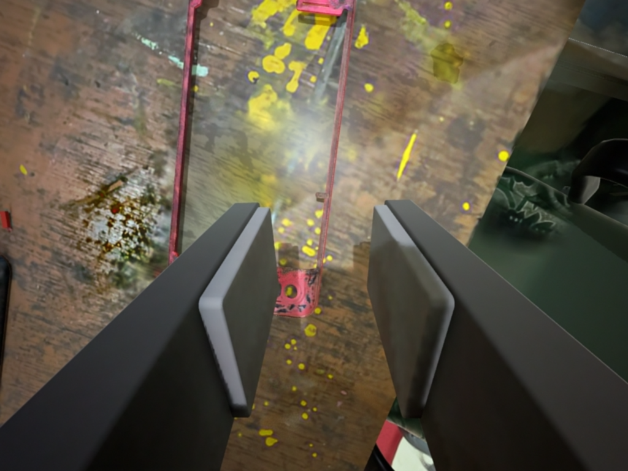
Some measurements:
1. How far away from the viewer does the surface at [283, 277] sit?
Looks like 5 inches.
2. Give me the depth of the surface at [348, 1].
The depth is 4 inches.
3. Give the depth of the surface at [518, 318] relative to the camera.
I'd estimate 1 inch.
4. Let me know whether the surface at [405, 330] is farther from the camera than 0.6 inches.
Yep
5. Going by depth from the camera, is the surface at [195, 417] the nearer one relative to the surface at [272, 289]?
Yep
